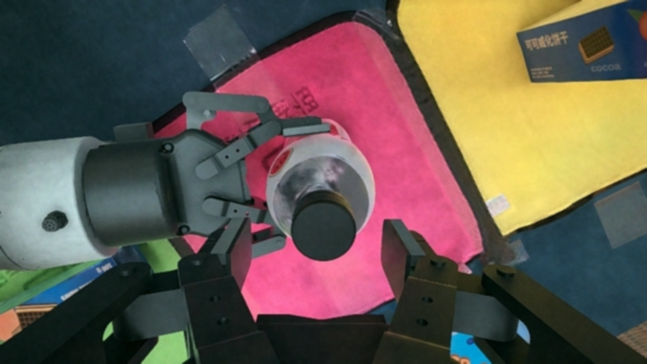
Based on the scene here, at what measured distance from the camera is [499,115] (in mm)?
366

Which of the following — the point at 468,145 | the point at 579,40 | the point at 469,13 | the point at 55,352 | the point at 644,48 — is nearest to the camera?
the point at 55,352

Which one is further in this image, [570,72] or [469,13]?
[469,13]

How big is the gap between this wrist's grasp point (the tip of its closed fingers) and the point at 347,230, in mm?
16

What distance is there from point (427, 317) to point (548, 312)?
1.38 inches

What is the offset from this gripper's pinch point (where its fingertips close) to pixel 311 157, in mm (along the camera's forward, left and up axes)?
(42, 4, 39)

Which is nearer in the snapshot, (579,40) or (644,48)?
(644,48)

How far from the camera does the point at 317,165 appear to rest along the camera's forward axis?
0.190 m

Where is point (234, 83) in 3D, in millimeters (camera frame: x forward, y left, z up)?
(351, 87, 96)

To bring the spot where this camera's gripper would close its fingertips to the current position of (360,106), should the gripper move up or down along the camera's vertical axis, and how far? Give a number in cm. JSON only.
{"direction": "up", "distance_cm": 10.1}

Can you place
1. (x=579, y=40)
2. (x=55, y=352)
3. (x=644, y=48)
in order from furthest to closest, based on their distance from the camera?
(x=579, y=40)
(x=644, y=48)
(x=55, y=352)

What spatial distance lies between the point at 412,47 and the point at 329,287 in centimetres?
27.0

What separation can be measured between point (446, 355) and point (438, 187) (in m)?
0.337

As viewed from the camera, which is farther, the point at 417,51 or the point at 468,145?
the point at 468,145

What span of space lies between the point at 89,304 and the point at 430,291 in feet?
0.270

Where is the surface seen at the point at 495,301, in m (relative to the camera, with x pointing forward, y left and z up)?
(0.103, -0.049, -0.034)

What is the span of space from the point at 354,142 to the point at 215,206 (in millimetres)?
165

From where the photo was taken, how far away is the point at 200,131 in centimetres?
25.8

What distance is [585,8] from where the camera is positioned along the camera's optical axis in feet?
0.928

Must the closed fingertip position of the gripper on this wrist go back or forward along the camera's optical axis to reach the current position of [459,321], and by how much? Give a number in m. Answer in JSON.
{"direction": "back", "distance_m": 0.046}

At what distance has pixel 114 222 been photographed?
23.2 centimetres

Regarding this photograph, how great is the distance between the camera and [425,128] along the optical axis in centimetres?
36.7

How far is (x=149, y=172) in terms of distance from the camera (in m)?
0.234

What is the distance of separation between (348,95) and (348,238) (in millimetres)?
224

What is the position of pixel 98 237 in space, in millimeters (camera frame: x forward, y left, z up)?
(236, 147, -36)

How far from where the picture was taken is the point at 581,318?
86mm

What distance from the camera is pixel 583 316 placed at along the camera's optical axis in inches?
3.41
